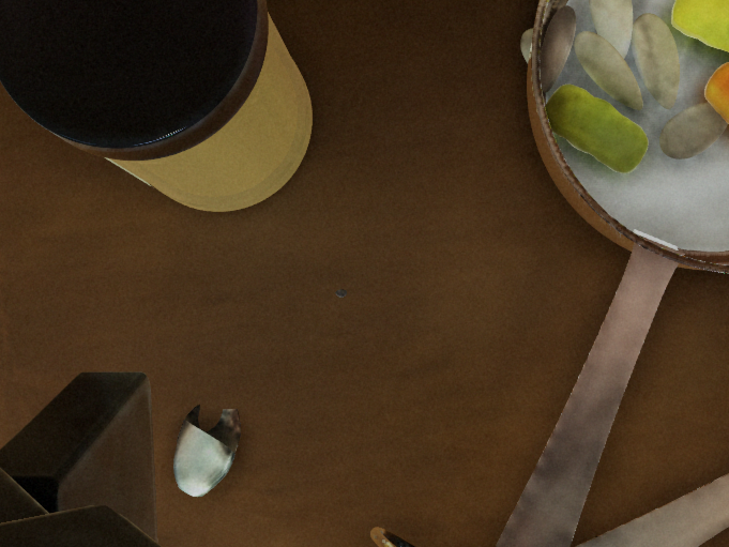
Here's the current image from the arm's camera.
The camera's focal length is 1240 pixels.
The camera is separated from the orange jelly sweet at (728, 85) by 10 in.
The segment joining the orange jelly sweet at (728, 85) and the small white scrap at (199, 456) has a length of 5 in.
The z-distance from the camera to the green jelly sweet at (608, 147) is 10 in.
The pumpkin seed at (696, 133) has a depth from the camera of 10 in.
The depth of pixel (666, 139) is 11 in.
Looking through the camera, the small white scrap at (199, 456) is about 11 in away.
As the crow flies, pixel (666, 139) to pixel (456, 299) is 2 in.
